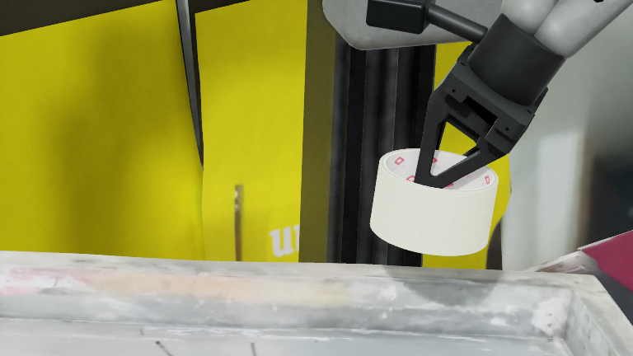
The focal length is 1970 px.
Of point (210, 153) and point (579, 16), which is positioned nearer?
point (579, 16)

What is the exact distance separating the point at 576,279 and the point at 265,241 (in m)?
1.048

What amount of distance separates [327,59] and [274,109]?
61.7cm

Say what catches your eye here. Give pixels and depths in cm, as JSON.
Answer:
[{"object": "tape roll", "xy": [438, 233], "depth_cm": 136.2}]

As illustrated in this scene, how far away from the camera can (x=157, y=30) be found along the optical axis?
239.3 cm

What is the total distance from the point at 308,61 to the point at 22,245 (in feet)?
1.805

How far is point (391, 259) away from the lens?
195.8 cm

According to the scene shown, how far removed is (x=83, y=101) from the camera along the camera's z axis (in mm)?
2344

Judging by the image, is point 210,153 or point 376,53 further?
point 210,153

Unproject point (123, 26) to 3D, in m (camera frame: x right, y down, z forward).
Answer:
(-0.232, -0.181, 2.364)

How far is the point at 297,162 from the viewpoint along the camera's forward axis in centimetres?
251.8

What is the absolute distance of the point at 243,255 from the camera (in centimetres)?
249.5

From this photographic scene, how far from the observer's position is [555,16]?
135.9 cm

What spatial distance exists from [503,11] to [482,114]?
75 mm

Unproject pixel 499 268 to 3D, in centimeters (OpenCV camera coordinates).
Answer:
(25.7, 12.7, 276.5)

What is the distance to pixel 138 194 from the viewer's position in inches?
94.71

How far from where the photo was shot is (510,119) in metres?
1.350

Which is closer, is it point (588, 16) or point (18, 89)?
point (588, 16)
